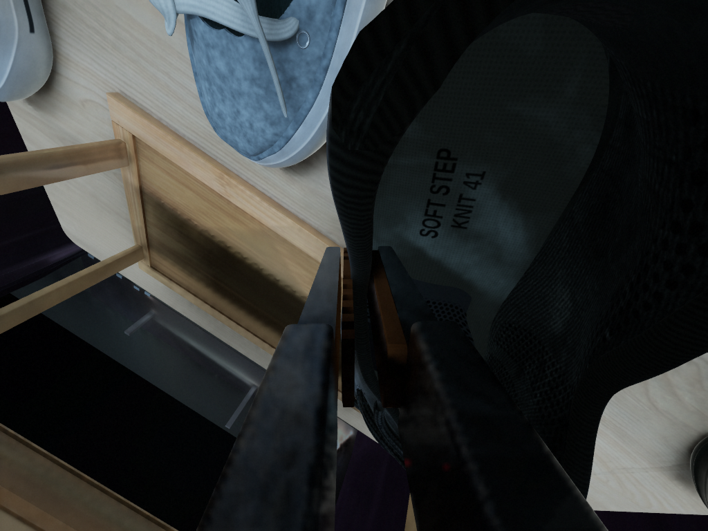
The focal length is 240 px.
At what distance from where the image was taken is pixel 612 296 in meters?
0.052

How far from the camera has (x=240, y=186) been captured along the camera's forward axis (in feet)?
0.642

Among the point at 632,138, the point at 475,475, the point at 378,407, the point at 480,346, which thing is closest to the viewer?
the point at 475,475

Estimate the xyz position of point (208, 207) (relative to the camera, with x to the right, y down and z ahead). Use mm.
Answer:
(-135, -53, 226)

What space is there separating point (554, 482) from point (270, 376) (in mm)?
25

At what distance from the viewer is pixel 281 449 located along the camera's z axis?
0.019m

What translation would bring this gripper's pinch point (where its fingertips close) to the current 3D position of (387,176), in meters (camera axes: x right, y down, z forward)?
(0.011, -0.036, 0.020)

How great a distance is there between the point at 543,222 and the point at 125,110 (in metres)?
0.290

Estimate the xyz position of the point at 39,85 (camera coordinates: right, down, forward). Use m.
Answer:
(-0.268, -0.153, 0.207)

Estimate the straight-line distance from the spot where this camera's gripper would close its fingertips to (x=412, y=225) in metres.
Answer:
0.042

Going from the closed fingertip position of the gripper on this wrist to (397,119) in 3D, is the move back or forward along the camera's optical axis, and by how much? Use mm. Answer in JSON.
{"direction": "back", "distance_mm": 55}

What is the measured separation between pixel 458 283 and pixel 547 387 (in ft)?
0.161

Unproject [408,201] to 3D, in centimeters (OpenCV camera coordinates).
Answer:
(2.2, -2.5, 9.7)

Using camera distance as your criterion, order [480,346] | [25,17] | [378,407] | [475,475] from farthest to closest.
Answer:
[25,17] > [480,346] > [378,407] > [475,475]

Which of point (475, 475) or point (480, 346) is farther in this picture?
point (480, 346)

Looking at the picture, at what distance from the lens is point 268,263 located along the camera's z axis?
240 mm

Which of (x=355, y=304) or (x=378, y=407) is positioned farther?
(x=378, y=407)

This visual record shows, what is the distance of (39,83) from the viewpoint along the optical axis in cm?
20.6

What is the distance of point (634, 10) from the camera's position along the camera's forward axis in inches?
0.73

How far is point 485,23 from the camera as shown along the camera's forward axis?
0.012 m

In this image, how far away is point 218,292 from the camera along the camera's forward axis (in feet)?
0.999

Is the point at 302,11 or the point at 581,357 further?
the point at 302,11

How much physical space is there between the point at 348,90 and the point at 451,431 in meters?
0.028

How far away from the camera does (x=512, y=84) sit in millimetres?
63

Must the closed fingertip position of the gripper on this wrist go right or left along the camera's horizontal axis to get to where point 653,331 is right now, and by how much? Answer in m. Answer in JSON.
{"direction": "right", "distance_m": 0.043}

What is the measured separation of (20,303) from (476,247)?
0.372 meters
